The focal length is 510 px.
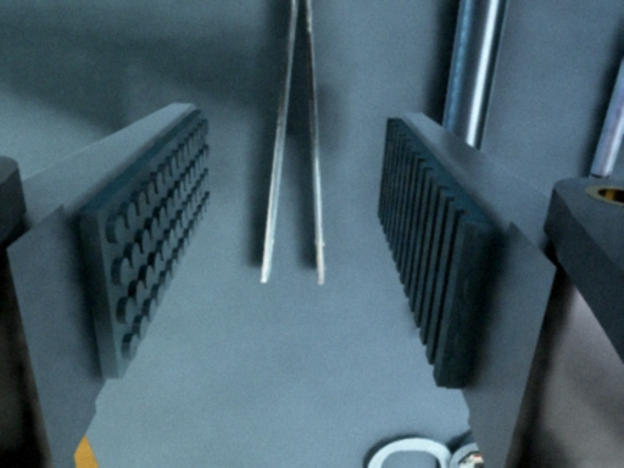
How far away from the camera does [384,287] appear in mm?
158

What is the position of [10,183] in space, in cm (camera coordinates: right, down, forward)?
(-2.4, -0.4, 4.2)

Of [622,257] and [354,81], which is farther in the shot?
[354,81]

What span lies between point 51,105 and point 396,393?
0.138m

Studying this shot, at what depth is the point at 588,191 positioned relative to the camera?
0.044 meters

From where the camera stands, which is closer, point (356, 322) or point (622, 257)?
point (622, 257)

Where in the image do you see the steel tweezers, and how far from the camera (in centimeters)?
(273, 205), 13.7 centimeters

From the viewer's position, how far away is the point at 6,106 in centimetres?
13.5

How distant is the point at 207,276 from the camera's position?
6.14 inches

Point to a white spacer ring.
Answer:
[444, 450]

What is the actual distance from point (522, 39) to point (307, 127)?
0.059m

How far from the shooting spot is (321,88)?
5.26 inches

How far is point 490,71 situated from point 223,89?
0.067 metres

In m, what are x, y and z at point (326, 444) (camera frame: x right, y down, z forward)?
(0.005, 0.076, 0.184)

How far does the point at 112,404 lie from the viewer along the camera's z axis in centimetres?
17.6

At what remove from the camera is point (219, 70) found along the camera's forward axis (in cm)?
13.2

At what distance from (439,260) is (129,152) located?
44 millimetres

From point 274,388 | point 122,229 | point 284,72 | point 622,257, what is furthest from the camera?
point 274,388

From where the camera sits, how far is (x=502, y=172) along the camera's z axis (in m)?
0.069
